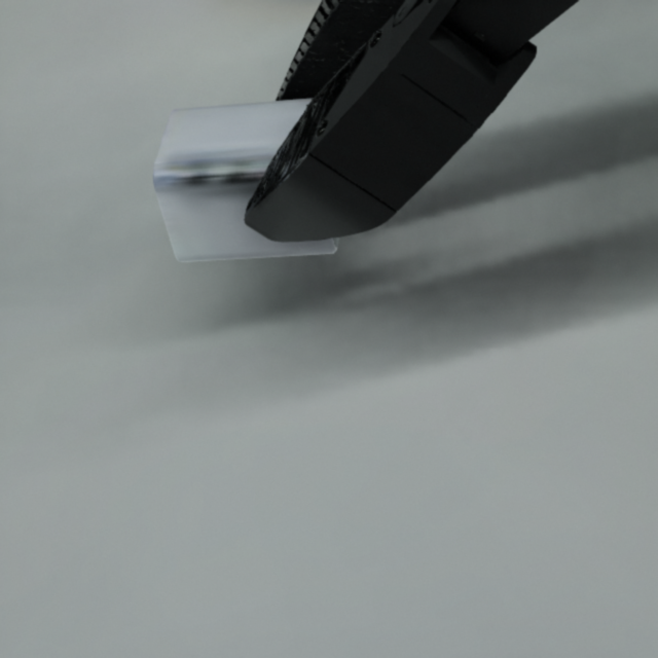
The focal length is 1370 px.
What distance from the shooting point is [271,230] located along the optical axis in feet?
1.205

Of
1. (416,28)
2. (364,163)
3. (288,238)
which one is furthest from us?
(288,238)

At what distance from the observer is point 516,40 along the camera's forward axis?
305 millimetres

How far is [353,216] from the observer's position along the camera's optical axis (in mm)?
335

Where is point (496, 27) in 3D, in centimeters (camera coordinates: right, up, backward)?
(3.7, 6.7, -30.3)

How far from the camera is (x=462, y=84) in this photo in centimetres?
30.9

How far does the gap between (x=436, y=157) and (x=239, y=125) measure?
0.259 ft

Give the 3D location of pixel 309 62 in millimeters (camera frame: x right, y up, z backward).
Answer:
(-5, 74, -382)

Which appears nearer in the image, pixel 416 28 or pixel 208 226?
pixel 416 28

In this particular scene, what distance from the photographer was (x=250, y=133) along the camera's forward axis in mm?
375

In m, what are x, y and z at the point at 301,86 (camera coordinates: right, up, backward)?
(-0.008, 0.068, -0.388)

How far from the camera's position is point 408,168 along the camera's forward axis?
0.322 m

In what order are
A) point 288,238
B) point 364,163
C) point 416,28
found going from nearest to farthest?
point 416,28 < point 364,163 < point 288,238

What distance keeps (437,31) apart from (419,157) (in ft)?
0.099

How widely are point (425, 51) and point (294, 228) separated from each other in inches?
2.79

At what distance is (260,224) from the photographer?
367mm

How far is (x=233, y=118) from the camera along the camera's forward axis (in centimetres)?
38.2

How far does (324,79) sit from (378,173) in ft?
0.233

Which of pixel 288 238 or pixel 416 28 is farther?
pixel 288 238

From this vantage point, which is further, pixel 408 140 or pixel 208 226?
pixel 208 226

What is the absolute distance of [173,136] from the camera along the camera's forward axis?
0.380m

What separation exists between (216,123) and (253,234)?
0.033 meters
